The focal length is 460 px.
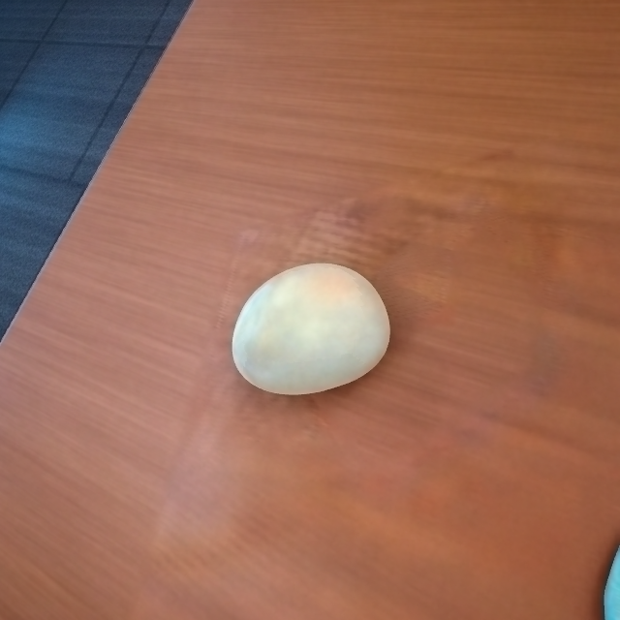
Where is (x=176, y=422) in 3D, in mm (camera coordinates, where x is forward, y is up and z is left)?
(178, -44, 52)

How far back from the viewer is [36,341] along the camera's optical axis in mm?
216

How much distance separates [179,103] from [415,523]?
22.3 cm

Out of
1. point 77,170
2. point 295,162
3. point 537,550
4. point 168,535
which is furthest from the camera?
point 77,170

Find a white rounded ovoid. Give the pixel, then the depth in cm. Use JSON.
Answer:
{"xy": [309, 321], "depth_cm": 13.4}

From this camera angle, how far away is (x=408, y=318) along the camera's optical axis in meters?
0.163

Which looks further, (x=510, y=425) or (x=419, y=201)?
(x=419, y=201)

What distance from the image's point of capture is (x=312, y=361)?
13.6 cm

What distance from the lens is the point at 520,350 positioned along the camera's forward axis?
0.486 feet

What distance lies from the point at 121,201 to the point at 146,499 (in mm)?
141

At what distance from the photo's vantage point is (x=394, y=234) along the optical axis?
6.92 inches

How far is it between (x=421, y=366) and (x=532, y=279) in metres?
0.047

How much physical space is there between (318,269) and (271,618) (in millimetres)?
111

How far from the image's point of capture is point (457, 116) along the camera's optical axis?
0.184 metres

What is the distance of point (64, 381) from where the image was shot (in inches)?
7.98

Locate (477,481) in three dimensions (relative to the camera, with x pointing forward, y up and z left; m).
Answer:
(0.140, -0.052, -0.051)

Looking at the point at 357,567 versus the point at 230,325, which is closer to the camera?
the point at 357,567

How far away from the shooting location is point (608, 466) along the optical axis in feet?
0.429
